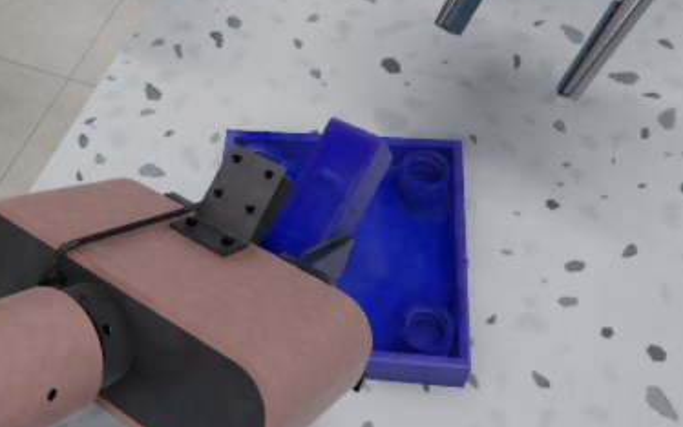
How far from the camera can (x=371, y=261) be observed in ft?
1.91

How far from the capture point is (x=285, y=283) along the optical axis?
32.9 centimetres

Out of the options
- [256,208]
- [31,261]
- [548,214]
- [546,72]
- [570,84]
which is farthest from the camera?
[546,72]

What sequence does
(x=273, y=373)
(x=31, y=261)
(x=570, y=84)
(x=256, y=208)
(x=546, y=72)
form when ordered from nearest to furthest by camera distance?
(x=273, y=373), (x=31, y=261), (x=256, y=208), (x=570, y=84), (x=546, y=72)

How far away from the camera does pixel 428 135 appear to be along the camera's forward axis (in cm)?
64.3

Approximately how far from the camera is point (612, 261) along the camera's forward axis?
594mm

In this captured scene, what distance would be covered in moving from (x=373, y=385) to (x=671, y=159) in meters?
0.27

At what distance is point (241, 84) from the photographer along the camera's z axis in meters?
0.67

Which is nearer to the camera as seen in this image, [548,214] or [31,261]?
[31,261]

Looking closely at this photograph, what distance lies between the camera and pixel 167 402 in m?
0.28

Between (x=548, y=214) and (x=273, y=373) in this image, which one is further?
(x=548, y=214)

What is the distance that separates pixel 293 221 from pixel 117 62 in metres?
0.32

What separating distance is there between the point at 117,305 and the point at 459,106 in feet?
1.39

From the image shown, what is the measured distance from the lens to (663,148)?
2.105 feet

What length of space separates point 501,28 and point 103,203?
1.467ft

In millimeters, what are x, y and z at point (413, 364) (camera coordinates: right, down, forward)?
(40, 87, 520)

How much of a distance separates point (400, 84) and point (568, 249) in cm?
17.4

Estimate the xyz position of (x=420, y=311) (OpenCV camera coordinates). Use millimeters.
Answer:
(47, 59, 542)

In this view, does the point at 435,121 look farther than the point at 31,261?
Yes

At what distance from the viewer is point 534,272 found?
589mm

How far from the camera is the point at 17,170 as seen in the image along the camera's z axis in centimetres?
149.8

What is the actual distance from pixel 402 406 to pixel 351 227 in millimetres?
146

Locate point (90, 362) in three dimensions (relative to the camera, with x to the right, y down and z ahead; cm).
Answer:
(-7.7, 4.6, 26.0)
